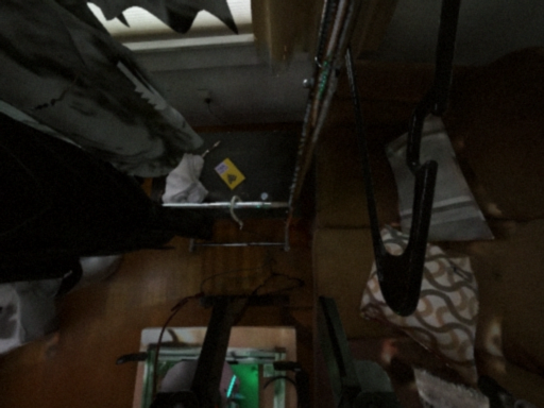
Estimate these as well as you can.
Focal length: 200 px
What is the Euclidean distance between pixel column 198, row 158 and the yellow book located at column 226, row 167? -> 189 mm
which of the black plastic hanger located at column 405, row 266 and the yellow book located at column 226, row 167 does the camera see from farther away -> the yellow book
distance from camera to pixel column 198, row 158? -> 1225 mm
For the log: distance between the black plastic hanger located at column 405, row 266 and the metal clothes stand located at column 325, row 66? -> 167 mm
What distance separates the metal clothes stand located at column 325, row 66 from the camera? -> 171 mm
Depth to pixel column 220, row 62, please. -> 1159 mm
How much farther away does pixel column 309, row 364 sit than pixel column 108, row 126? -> 1180 mm
